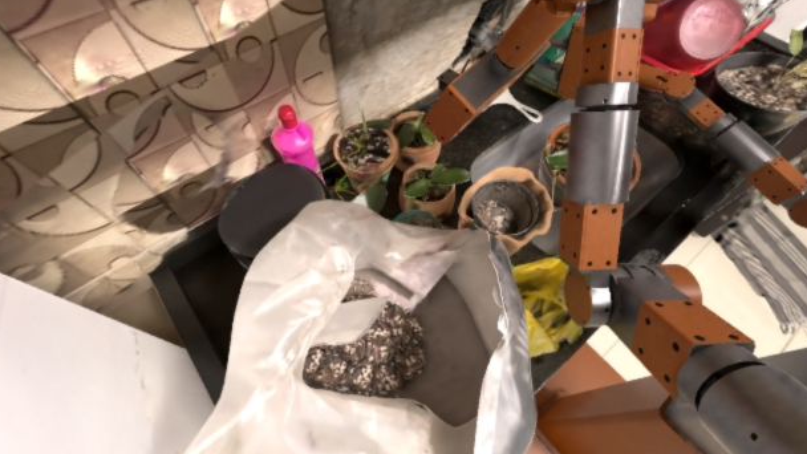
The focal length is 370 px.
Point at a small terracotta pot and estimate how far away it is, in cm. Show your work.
Location: (422, 191)
Endpoints: (400, 182), (455, 195)
Apparent span = √((455 − 400)² + (195 − 182)²) = 57 px
Real span ≈ 10.3 cm
Depth = focal length × real span / apparent span = 370 × 10.3 / 57 = 66.9 cm
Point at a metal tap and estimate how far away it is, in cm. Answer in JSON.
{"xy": [485, 40], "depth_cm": 85.3}
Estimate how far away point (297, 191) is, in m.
0.578
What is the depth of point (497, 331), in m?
0.434
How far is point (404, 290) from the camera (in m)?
0.540
